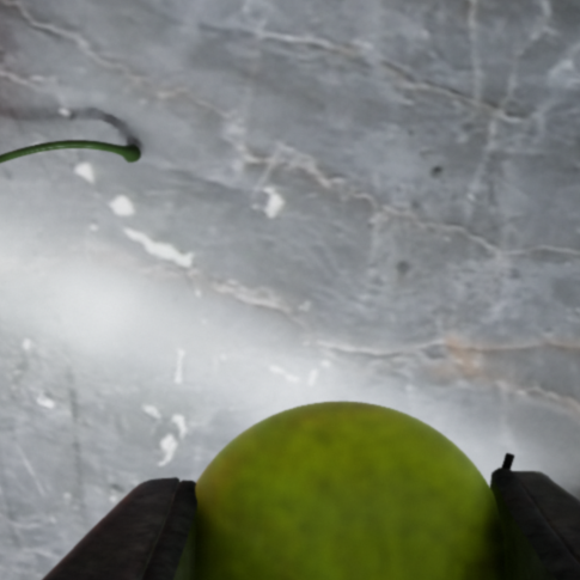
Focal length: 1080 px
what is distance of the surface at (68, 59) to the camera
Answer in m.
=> Approximately 0.191 m
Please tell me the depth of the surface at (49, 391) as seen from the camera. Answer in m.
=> Approximately 0.217 m
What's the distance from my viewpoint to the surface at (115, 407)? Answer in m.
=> Approximately 0.218 m
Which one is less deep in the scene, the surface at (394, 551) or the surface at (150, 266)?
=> The surface at (394, 551)
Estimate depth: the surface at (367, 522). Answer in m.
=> Approximately 0.087 m
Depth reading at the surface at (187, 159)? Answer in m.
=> Approximately 0.197 m
